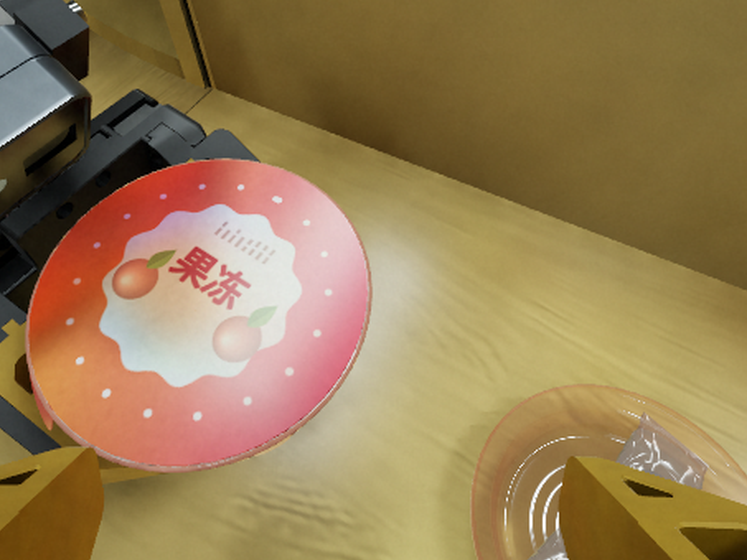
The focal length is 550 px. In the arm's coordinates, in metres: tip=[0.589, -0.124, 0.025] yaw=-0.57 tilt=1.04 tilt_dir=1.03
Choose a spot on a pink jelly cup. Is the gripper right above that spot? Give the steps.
Pink jelly cup: at (188, 279)
Spot straight below the gripper: (351, 552)
Offset right in the picture: about -0.040 m
Offset up in the picture: about 0.051 m
Picture right, in the arm's axes = (cos(yaw), sin(yaw)) = (cos(-0.57), sin(-0.57)) = (0.842, -0.540)
Picture up, in the arm's axes = (-sin(yaw), cos(yaw)) = (0.540, 0.842)
Move = offset right * picture right + offset up * picture up = -0.040 * (0.842, -0.540) + 0.051 * (0.540, 0.842) = (-0.006, 0.065) m
New position = tip + move = (0.589, -0.124) + (-0.006, 0.065) = (0.583, -0.059) m
Distance to move = sqrt((-0.006)^2 + 0.065^2) = 0.065 m
Lined up (within 0.02 m)? 0.065 >= 0.02, so no
